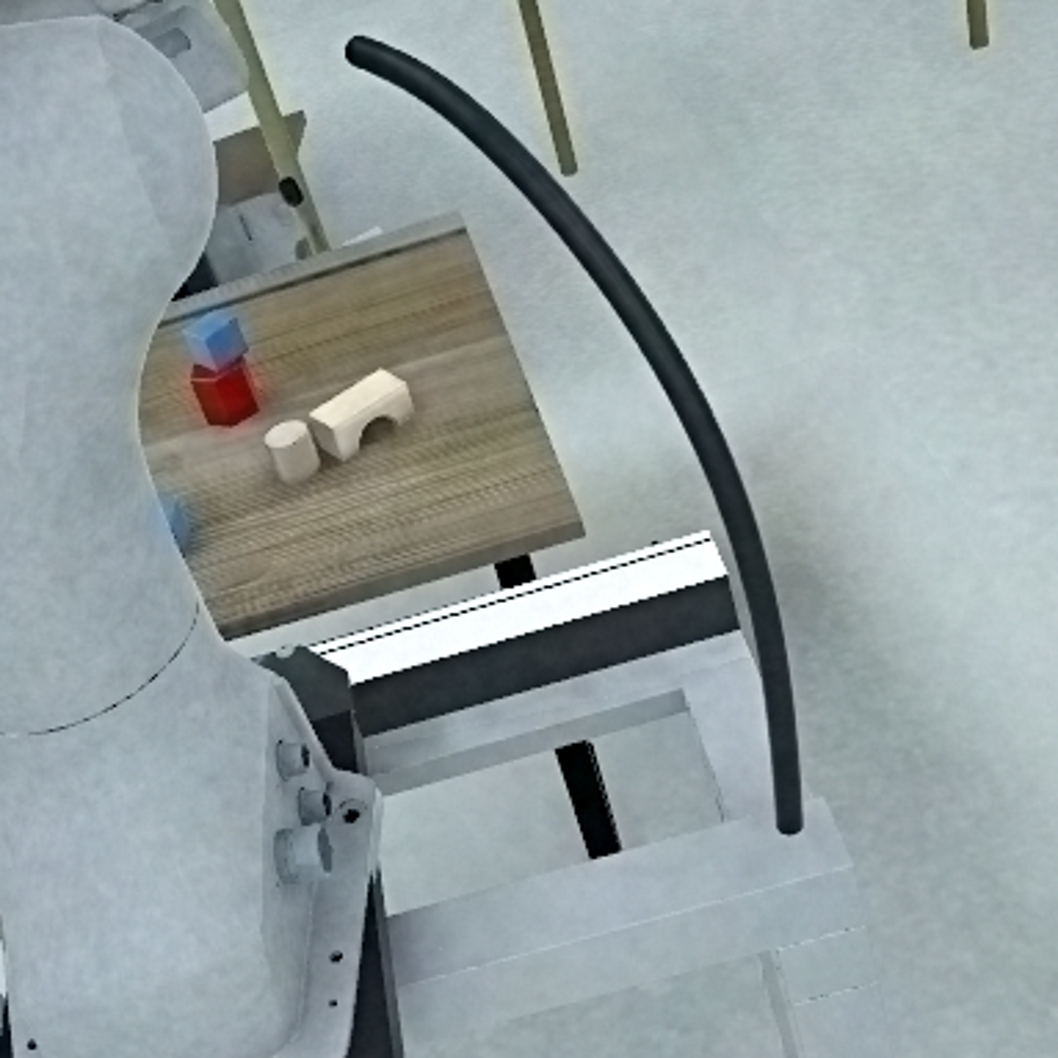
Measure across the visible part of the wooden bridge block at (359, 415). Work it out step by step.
Actual span ≈ 6.7 cm
Endpoints: (319, 441), (405, 387)
Span in pixels = √((405 − 319)² + (441 − 387)²) = 102 px
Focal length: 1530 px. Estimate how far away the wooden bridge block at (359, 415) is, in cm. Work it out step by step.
Distance = focal length × actual span / span in pixels = 1530 × 6.7 / 102 = 100.5 cm
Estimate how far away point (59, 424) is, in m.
0.537
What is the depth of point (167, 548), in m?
0.617
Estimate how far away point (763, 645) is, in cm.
59.0
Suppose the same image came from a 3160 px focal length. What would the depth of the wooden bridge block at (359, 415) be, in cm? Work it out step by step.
Distance = focal length × actual span / span in pixels = 3160 × 6.7 / 102 = 207.6 cm
